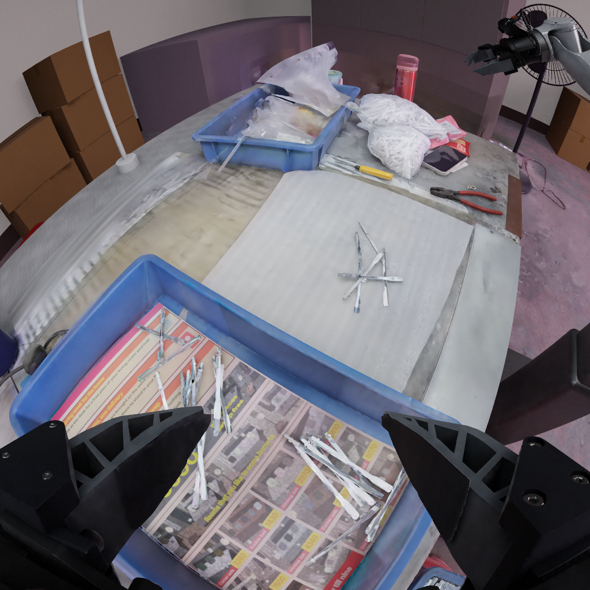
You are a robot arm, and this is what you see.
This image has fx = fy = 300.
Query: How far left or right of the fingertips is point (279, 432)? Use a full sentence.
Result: The left/right displacement of point (279, 432) relative to the tool tip is 2.2 centimeters left.
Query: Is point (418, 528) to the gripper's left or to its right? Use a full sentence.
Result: In the photo, point (418, 528) is found to the right of the gripper.
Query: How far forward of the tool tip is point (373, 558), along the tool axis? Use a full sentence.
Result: Measured along the approach axis, the fingertips are short of point (373, 558) by 7.3 centimeters.
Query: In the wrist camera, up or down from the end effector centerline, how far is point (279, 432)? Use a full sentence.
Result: For the arm to point straight at point (279, 432), its up/down shift in the gripper's own frame is 10.7 centimeters down.
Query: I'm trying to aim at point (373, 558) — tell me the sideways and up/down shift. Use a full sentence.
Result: Along its own axes, the gripper should go toward point (373, 558) by 7.2 centimeters right and 19.8 centimeters down.
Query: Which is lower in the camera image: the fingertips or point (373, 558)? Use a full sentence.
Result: Point (373, 558) is lower in the camera image.
